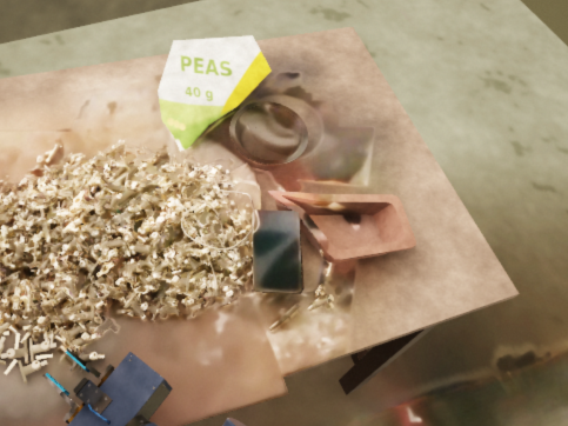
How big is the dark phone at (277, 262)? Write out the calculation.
Real size ≈ 14.9 cm
Opposite edges: (277, 210), (277, 293)
Apparent size = 293 - 210 = 83 px
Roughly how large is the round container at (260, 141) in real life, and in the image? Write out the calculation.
Real size ≈ 16.8 cm
Opposite edges: (229, 133), (307, 133)
Apparent size = 307 - 229 = 78 px
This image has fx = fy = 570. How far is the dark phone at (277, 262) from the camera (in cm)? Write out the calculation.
Distance from the camera = focal length × real size / apparent size = 570 × 14.9 / 83 = 102.3 cm
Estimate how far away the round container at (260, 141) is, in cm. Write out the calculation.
Distance from the camera = focal length × real size / apparent size = 570 × 16.8 / 78 = 122.8 cm
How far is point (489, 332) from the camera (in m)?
1.980
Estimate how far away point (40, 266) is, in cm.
98.3
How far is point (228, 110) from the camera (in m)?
1.220
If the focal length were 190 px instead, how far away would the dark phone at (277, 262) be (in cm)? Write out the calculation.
Distance from the camera = focal length × real size / apparent size = 190 × 14.9 / 83 = 34.1 cm
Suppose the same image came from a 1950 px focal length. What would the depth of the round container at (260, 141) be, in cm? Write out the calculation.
Distance from the camera = focal length × real size / apparent size = 1950 × 16.8 / 78 = 420.0 cm
